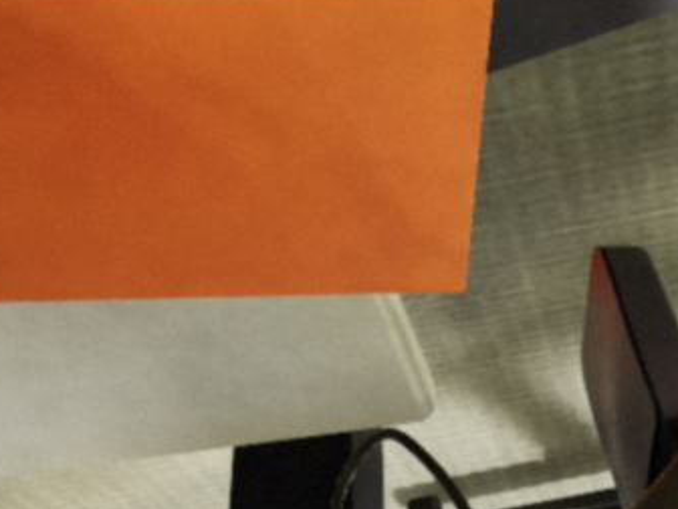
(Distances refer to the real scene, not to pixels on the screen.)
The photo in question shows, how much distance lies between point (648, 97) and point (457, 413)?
60.5 cm

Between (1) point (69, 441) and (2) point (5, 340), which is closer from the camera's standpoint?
(2) point (5, 340)

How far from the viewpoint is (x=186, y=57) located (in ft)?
0.839

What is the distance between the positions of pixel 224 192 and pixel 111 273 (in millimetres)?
54

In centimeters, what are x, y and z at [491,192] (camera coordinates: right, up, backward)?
(15.3, 6.2, -105.3)

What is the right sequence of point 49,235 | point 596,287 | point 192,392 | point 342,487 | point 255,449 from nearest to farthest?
point 596,287 → point 49,235 → point 192,392 → point 342,487 → point 255,449

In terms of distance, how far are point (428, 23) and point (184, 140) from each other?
0.244 feet

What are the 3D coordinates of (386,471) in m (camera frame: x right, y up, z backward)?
(0.070, -0.318, -1.564)

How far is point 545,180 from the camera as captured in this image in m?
1.038

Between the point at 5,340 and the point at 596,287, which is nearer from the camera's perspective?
the point at 596,287

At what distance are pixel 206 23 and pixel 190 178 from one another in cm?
5.7

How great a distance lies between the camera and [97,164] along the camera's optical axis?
28.7 cm

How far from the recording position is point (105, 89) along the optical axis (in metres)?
0.265

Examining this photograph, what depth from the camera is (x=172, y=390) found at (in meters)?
0.472

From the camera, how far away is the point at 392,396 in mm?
477

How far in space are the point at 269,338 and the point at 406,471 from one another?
1.170 metres

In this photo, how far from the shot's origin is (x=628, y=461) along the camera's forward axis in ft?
0.400

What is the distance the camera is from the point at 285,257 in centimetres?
32.1

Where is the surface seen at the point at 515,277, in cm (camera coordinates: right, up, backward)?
(19.6, -2.6, -117.1)

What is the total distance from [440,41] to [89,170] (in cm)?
10.4

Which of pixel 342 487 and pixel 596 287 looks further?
pixel 342 487

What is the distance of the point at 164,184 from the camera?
0.965 feet

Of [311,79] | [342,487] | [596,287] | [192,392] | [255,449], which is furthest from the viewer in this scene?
[255,449]
